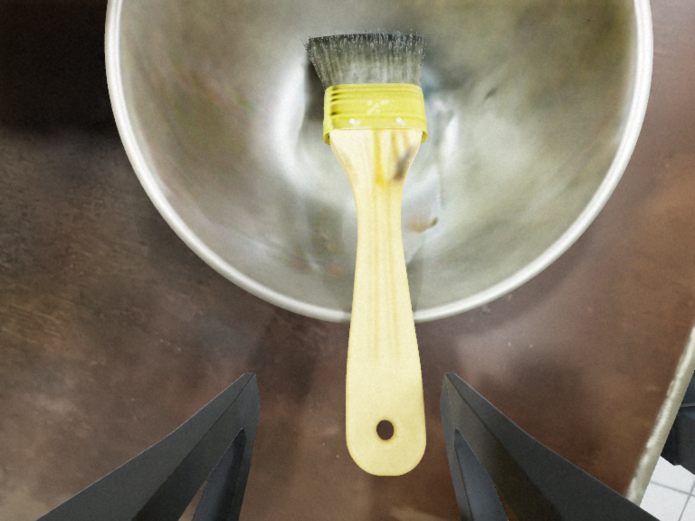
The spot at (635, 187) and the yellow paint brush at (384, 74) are 15 centimeters apart.
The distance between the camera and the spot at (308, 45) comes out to 17 centimeters.
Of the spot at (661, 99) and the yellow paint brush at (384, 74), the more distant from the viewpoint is the spot at (661, 99).
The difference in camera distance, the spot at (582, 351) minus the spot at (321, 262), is 4 centimeters.
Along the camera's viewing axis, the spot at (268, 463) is 20 centimeters out.
